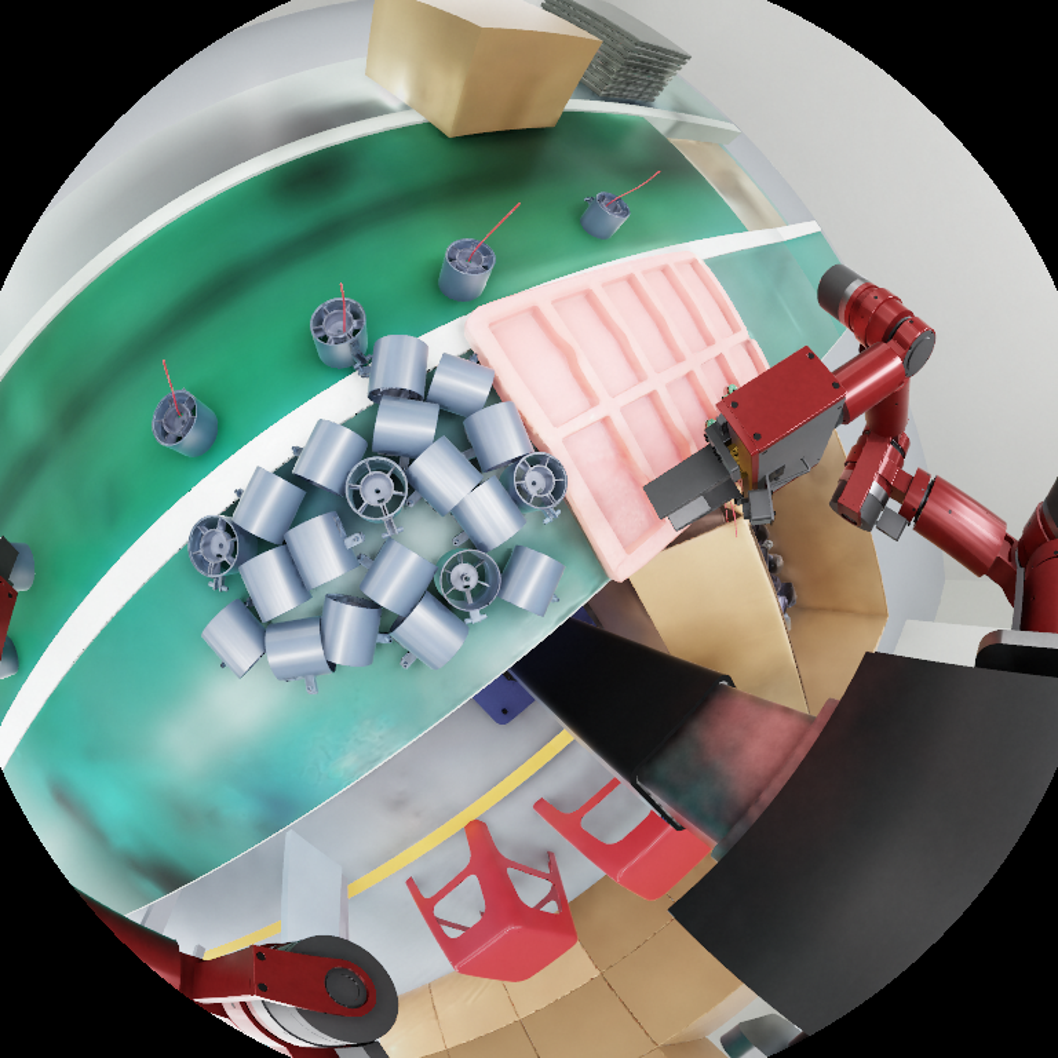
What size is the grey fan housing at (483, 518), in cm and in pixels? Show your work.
Real size ≈ 7.1 cm
Edge pixels: (451, 542), (512, 498)
Apparent size = √((512 - 451)² + (542 - 498)²) = 75 px
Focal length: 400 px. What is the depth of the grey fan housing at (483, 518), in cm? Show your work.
Distance from the camera = focal length · real size / apparent size = 400 · 7.1 / 75 = 37.9 cm
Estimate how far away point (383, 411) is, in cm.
31.5
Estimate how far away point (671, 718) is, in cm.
38.3
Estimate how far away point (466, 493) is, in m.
0.338
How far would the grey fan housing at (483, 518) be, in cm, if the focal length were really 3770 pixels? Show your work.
Distance from the camera = focal length · real size / apparent size = 3770 · 7.1 / 75 = 356.9 cm
